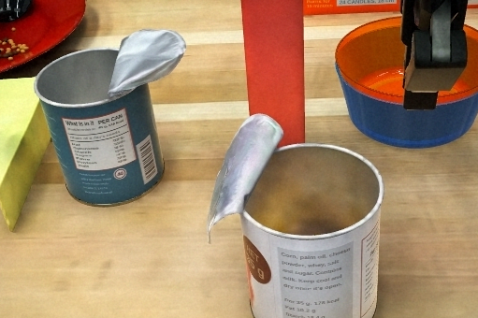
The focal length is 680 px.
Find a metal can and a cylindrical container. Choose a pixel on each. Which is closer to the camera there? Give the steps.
Metal can: pixel (90, 114), depth ~ 43.5 cm
Cylindrical container: pixel (273, 190), depth ~ 39.2 cm
Comparison: 39.2 < 43.5
Closer to the camera: cylindrical container
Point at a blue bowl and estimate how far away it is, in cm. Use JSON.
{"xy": [430, 132], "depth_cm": 49.0}
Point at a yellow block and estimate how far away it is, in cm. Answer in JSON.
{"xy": [14, 124], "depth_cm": 51.0}
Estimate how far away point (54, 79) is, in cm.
48.2
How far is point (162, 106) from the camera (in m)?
0.583
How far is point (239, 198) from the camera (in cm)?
33.9
